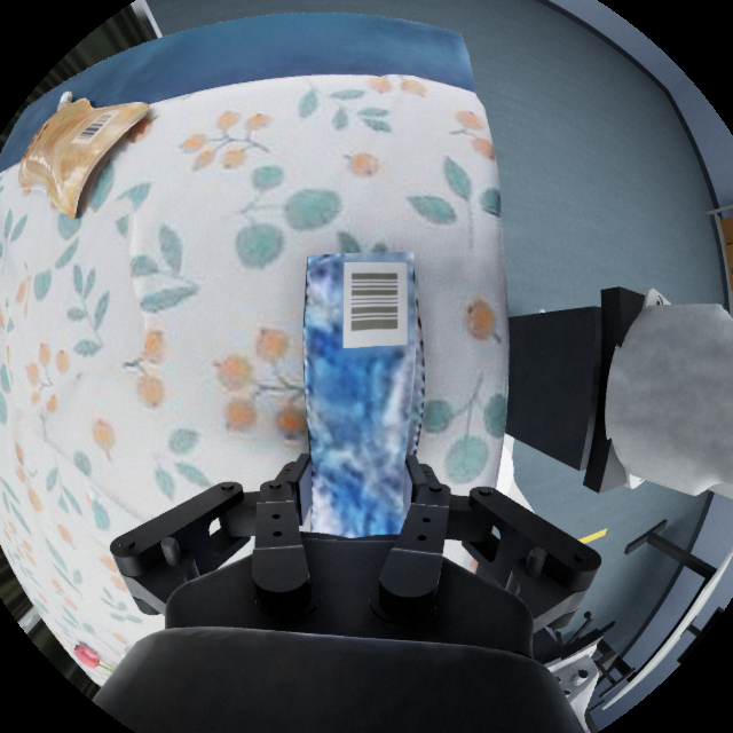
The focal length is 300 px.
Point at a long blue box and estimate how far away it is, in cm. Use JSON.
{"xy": [368, 347], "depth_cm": 13.2}
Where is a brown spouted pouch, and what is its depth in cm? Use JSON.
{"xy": [68, 209], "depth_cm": 12.6}
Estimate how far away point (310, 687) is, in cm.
1.4
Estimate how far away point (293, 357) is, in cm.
16.4
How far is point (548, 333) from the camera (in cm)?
25.5
